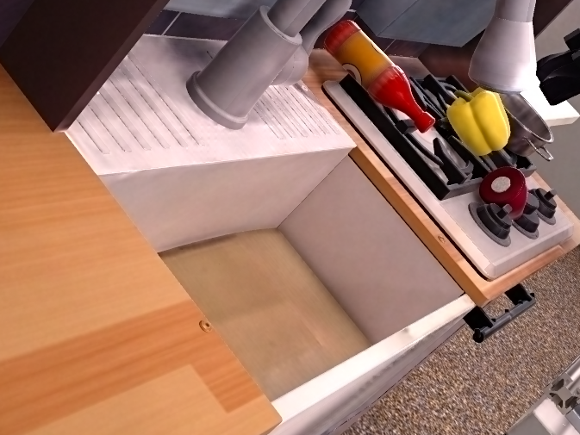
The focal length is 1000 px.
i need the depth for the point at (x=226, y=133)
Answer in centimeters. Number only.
66.0
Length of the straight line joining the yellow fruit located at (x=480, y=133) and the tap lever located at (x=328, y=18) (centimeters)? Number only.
26.3
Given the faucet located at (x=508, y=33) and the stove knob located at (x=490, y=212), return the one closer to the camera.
faucet
